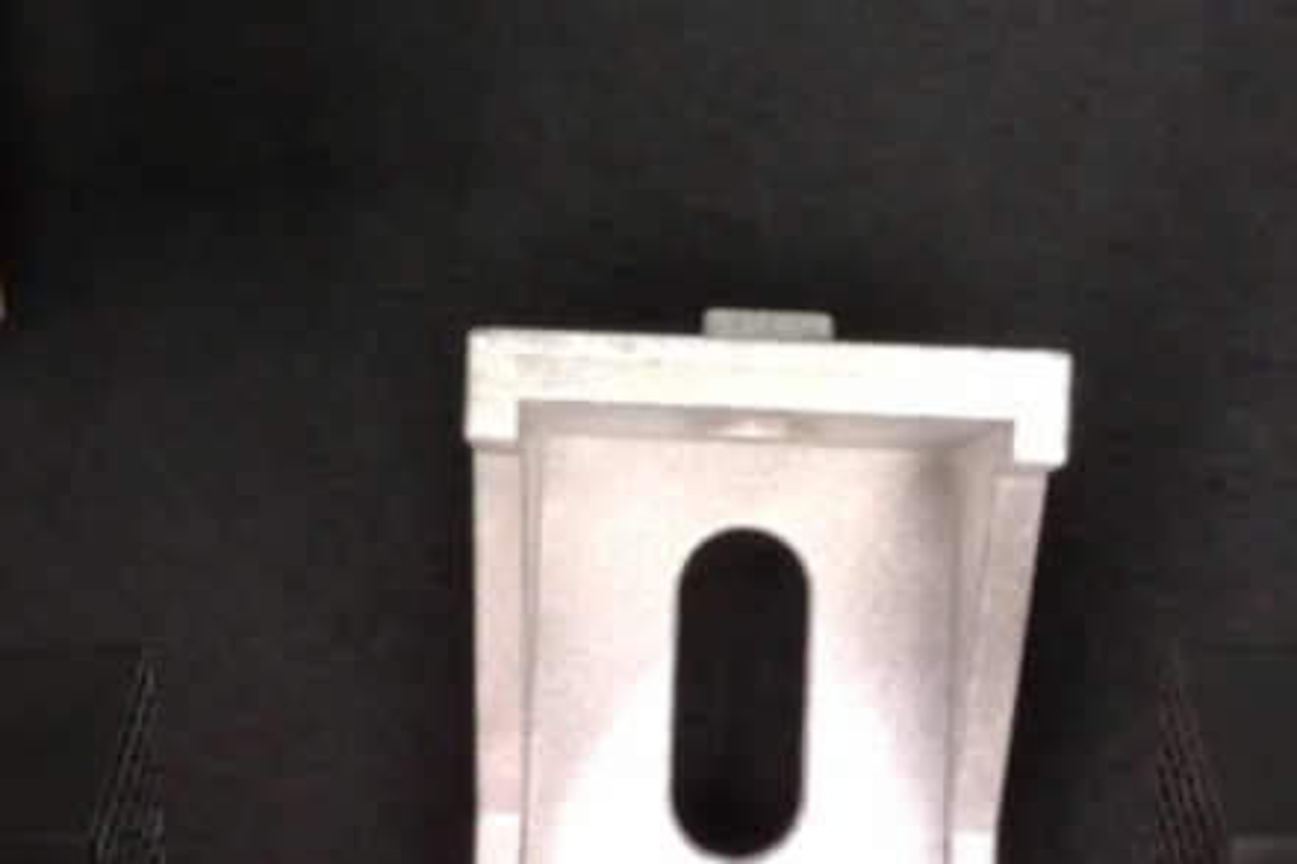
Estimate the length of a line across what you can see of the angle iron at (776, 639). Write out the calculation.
Actual size ≈ 3.5 cm
Opposite edges: (474, 625), (1022, 651)
Apparent size = √((1022 − 474)² + (651 − 625)²) = 549 px
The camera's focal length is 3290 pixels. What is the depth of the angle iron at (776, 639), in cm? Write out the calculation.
Distance from the camera = focal length × actual size ÷ apparent size = 3290 × 3.5 ÷ 549 = 21.0 cm
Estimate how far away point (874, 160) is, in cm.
23.1
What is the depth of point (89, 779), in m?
0.146
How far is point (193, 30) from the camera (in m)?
0.232
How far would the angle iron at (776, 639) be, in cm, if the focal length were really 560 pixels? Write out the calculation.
Distance from the camera = focal length × actual size ÷ apparent size = 560 × 3.5 ÷ 549 = 3.6 cm
